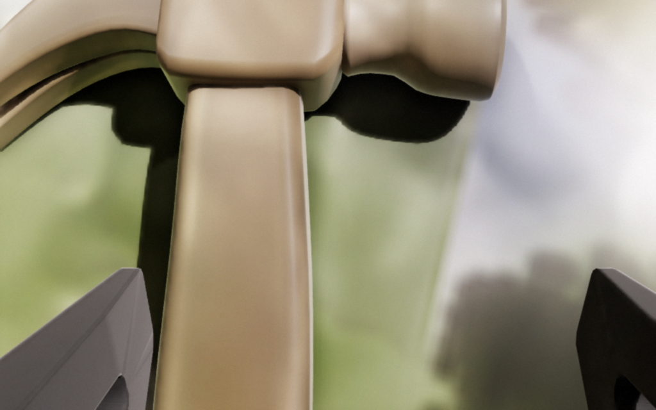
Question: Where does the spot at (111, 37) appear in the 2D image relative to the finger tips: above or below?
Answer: In the 2D image, the spot at (111, 37) is above the finger tips.

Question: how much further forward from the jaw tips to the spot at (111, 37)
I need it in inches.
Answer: Looks like 3in.

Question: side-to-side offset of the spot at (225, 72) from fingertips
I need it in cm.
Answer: Looks like 3cm to the left.

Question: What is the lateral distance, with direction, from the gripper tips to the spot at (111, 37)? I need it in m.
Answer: Looks like 0.05m to the left.

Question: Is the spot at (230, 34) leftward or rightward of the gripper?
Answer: The answer is left.

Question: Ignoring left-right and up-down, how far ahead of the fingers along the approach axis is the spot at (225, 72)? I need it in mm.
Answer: 62mm from the fingertips.

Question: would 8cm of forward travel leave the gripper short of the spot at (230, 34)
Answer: No.

